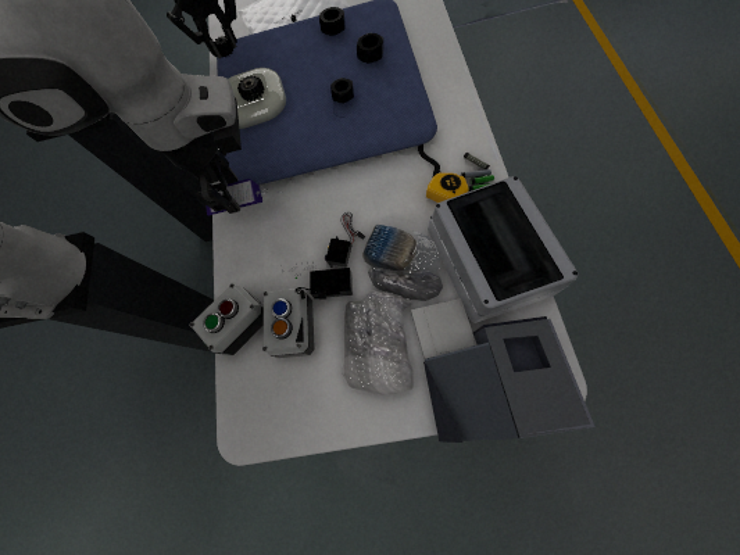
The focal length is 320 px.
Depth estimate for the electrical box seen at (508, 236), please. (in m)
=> 0.496 m
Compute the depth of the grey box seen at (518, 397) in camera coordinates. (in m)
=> 0.438 m
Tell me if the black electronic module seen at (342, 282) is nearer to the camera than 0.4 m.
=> no
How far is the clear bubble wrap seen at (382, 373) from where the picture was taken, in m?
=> 0.495 m
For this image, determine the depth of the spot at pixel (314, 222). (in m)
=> 0.617 m
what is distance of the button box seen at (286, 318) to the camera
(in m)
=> 0.492 m
